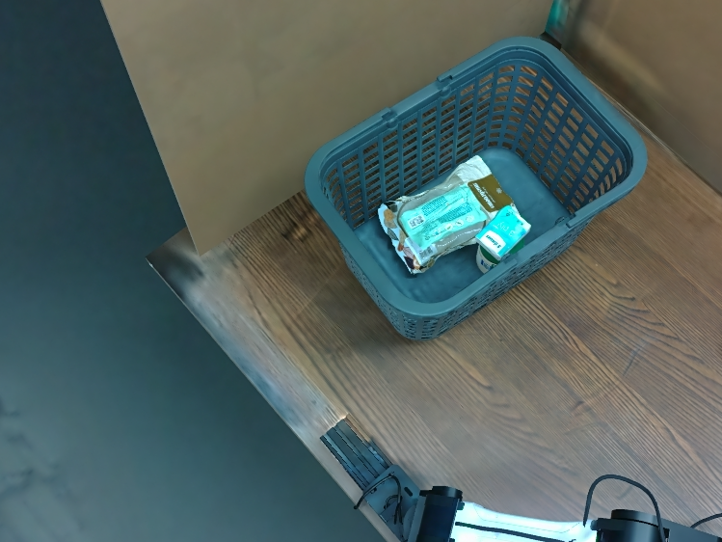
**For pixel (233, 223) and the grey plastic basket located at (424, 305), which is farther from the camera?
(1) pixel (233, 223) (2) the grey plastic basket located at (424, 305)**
1

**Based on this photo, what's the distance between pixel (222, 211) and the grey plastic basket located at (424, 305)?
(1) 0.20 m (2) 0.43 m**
2

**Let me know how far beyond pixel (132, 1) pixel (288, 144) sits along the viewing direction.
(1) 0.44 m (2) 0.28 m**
1

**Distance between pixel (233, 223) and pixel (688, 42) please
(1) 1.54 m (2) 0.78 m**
2

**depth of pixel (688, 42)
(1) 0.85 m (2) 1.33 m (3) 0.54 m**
2

